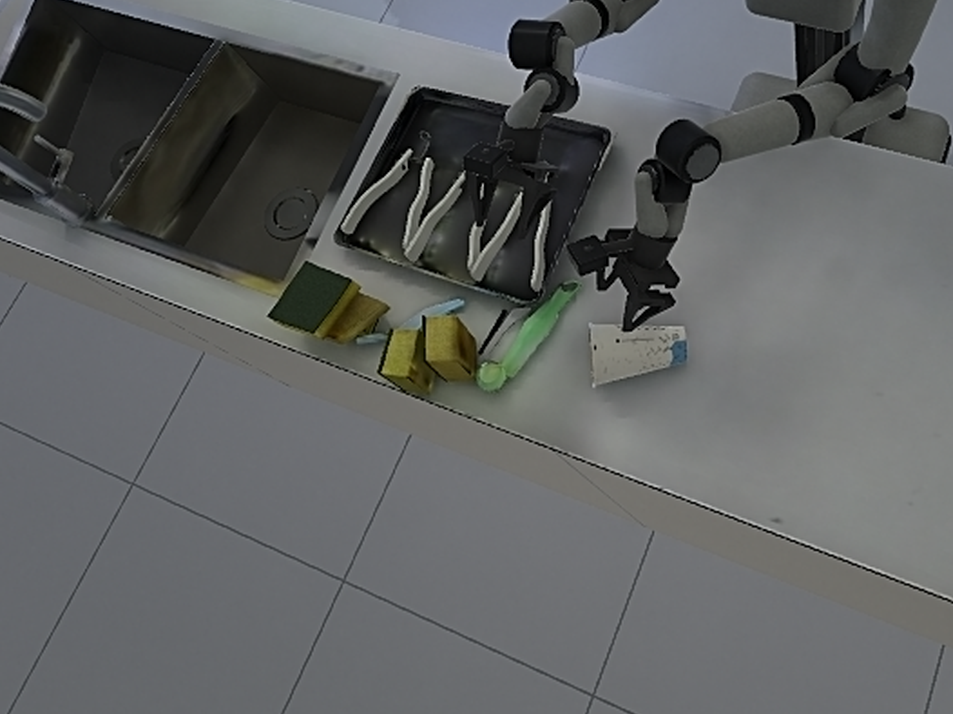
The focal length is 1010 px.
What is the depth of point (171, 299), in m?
1.61
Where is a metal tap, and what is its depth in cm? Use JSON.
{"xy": [2, 95], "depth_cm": 141.4}
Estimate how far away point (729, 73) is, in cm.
252.2
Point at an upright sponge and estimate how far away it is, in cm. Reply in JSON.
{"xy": [404, 356], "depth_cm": 139.5}
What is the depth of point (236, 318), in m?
1.58
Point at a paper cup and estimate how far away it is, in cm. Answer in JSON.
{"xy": [640, 348], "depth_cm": 136.5}
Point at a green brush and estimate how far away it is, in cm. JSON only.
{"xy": [486, 377], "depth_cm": 142.3}
